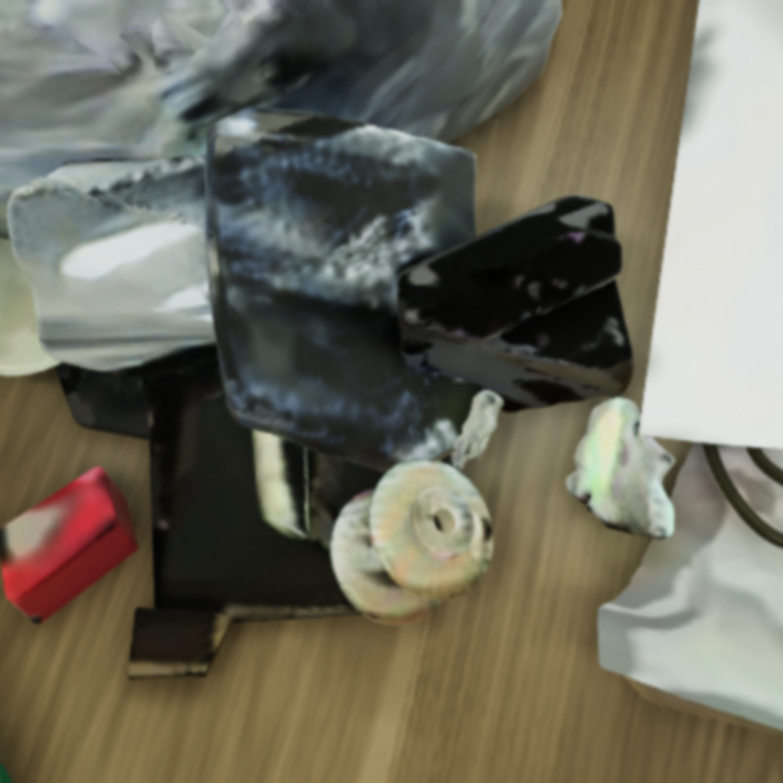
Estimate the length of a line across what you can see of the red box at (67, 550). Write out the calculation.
Physical size: about 4.0 cm
Endpoints: (34, 506), (93, 583)
Apparent size = sqrt((93 - 34)^2 + (583 - 506)^2) = 97 px
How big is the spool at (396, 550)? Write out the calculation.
Physical size: about 6.6 cm
Endpoints: (340, 588), (480, 496)
Apparent size = sqrt((480 - 340)^2 + (588 - 496)^2) = 168 px
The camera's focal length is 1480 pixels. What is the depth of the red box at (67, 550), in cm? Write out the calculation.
Depth = focal length * physical size / apparent size = 1480 * 4.0 / 97 = 61.0 cm
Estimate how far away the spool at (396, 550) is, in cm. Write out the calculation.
Depth = focal length * physical size / apparent size = 1480 * 6.6 / 168 = 58.1 cm
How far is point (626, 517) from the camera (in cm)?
58.8
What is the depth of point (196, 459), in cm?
62.1
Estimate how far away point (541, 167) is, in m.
0.710
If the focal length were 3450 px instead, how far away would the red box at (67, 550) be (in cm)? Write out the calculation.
Depth = focal length * physical size / apparent size = 3450 * 4.0 / 97 = 142.3 cm
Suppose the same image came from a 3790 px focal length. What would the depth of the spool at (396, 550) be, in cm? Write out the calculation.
Depth = focal length * physical size / apparent size = 3790 * 6.6 / 168 = 148.9 cm
